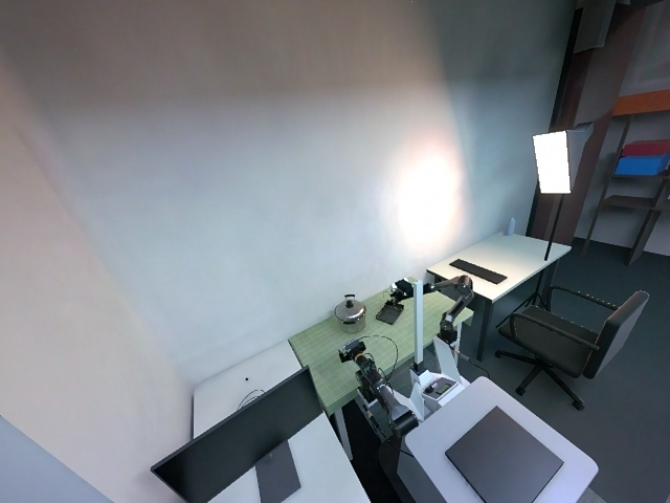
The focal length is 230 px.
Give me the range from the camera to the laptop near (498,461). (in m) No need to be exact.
0.8 metres

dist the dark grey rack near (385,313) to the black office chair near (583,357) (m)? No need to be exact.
1.3 metres

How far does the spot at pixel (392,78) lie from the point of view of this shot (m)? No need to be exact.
1.4 metres

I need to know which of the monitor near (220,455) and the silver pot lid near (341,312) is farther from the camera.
The silver pot lid

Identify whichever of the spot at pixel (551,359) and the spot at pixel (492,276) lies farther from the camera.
The spot at pixel (492,276)

